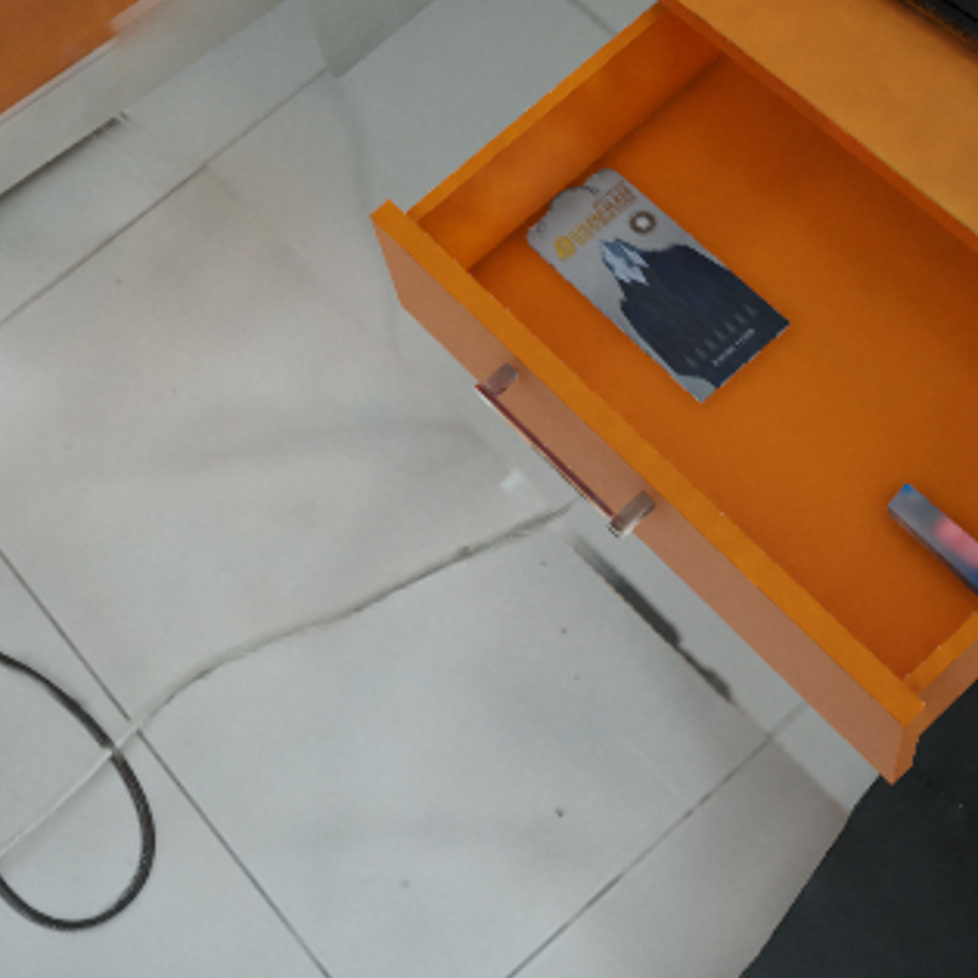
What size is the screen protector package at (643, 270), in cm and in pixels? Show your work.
Real size ~ 16.3 cm
Edge pixels: (559, 193), (745, 363)
Apparent size = sqrt((745 - 559)**2 + (363 - 193)**2) = 252 px
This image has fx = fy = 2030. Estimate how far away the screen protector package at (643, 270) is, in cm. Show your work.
Depth = focal length * real size / apparent size = 2030 * 16.3 / 252 = 131.3 cm
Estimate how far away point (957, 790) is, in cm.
161.3
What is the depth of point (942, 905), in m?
1.572
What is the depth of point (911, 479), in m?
1.156
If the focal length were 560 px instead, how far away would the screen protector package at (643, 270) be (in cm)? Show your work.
Depth = focal length * real size / apparent size = 560 * 16.3 / 252 = 36.2 cm
